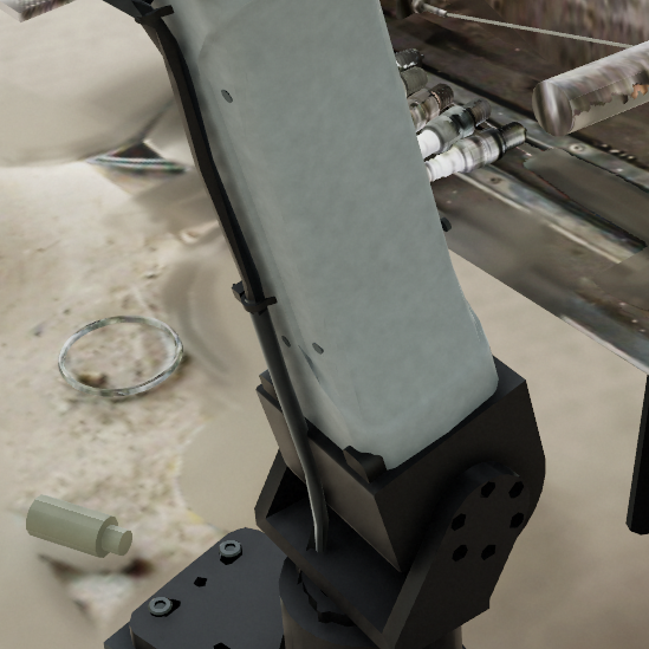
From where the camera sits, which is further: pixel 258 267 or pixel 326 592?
pixel 326 592

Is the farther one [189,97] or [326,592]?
[326,592]

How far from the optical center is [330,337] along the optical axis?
0.537m

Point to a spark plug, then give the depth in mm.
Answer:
(452, 161), 954 mm

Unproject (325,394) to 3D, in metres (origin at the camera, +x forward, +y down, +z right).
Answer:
(0.557, 0.021, 0.000)

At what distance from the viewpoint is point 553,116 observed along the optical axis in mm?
839

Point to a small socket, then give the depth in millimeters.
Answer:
[60, 516], 1104 millimeters

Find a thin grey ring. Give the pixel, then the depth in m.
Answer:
(176,361), 1.245 m

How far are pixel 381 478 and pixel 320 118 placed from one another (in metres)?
0.129

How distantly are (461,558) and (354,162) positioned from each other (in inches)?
5.97

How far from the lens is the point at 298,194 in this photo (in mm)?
500

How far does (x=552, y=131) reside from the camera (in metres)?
0.844

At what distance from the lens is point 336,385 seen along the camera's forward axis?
0.551 meters

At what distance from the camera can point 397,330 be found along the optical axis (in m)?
0.548

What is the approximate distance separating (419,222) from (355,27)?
0.074m

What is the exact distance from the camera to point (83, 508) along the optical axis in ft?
3.633

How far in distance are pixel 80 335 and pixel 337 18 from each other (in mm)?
826

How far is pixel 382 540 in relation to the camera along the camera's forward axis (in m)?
0.587

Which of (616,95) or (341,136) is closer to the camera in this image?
(341,136)

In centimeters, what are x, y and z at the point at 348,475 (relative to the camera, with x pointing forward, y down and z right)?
(57.5, 4.7, 0.7)
